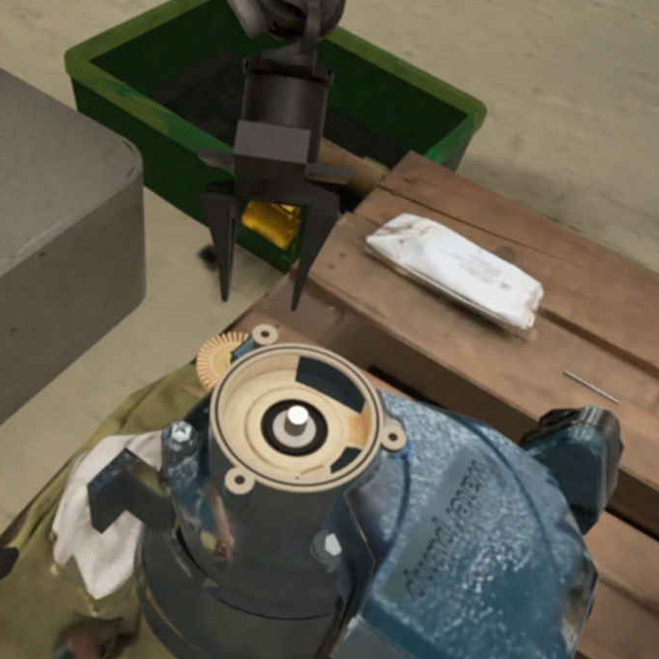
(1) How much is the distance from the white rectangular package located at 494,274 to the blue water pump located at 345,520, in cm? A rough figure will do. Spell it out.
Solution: Thirty-seven centimetres
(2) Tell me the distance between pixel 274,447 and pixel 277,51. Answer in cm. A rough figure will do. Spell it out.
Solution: Twenty-eight centimetres
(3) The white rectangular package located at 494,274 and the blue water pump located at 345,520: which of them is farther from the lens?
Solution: The white rectangular package
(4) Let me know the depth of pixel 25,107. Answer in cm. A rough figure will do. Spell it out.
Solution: Seventy-nine centimetres
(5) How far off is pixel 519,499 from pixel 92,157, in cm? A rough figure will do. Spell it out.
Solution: Fifty-eight centimetres
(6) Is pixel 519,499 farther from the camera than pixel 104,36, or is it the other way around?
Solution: Pixel 104,36
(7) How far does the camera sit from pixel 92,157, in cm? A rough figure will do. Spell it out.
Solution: Seventy-six centimetres
